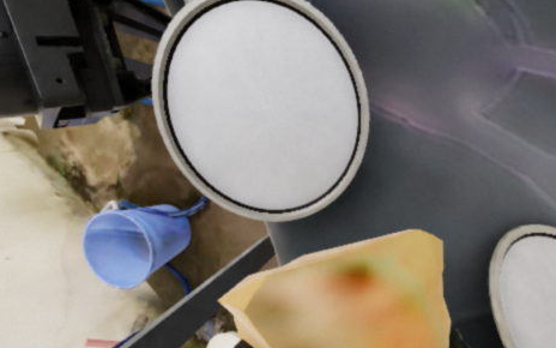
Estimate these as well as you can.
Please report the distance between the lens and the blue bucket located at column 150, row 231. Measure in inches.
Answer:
42.1 inches.
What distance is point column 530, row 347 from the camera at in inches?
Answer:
4.8 inches.
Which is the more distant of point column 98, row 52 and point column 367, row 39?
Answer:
Point column 367, row 39.
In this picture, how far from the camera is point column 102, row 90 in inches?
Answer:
6.8 inches.
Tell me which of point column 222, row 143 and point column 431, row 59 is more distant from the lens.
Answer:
Point column 431, row 59.
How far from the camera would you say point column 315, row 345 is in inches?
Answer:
2.6 inches.
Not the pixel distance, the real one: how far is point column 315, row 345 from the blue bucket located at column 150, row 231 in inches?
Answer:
42.7 inches.
